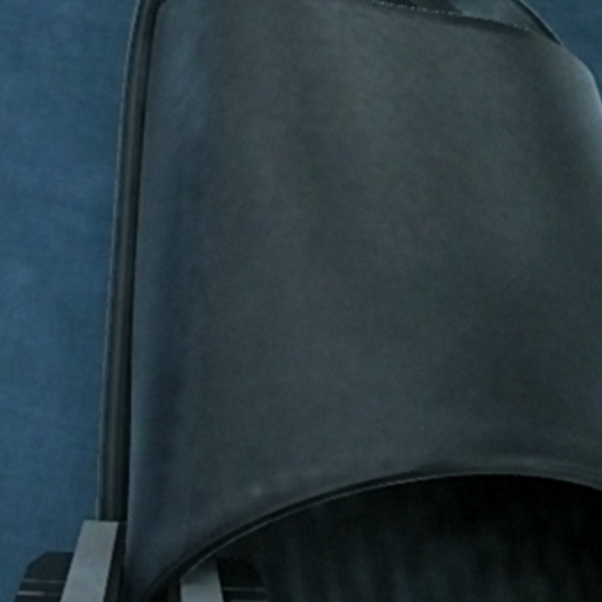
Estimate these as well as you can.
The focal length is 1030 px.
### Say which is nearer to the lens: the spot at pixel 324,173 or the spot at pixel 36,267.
The spot at pixel 324,173

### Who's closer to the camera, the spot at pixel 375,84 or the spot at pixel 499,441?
The spot at pixel 499,441

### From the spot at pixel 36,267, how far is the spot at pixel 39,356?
0.020m

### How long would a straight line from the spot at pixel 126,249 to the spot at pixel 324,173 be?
0.043m

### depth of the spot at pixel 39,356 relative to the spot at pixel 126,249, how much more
0.033m

